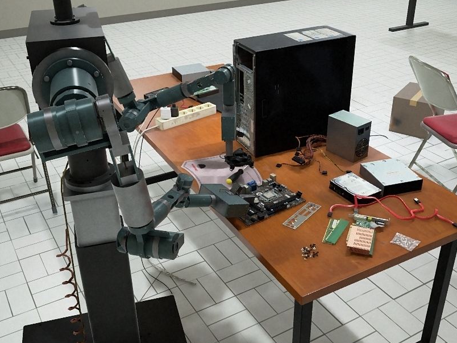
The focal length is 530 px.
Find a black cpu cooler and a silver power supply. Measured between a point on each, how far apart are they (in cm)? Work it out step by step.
Black cpu cooler: pixel (242, 158), depth ≈ 184.0 cm
Silver power supply: pixel (353, 129), depth ≈ 193.8 cm
Gap across the image ≈ 42.1 cm
Depth gap = 193.8 − 184.0 = 9.8 cm
Distance = √(gap across the image² + depth gap²) = √(42.1² + 9.8²) = 43.2 cm
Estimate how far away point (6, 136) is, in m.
2.991
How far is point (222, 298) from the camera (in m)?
2.438
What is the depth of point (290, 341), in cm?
221.1
